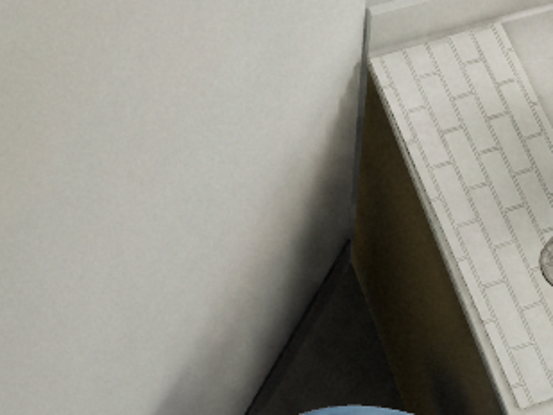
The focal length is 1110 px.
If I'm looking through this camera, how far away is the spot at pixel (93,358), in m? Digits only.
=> 1.25
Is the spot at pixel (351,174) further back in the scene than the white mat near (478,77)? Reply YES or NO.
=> YES
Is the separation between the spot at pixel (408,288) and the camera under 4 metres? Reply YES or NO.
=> YES
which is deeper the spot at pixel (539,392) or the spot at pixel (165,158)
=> spot at pixel (539,392)
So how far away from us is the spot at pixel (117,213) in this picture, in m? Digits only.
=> 1.12
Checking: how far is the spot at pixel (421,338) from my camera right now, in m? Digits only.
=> 1.97
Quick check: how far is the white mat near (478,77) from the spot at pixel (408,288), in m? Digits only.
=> 0.44
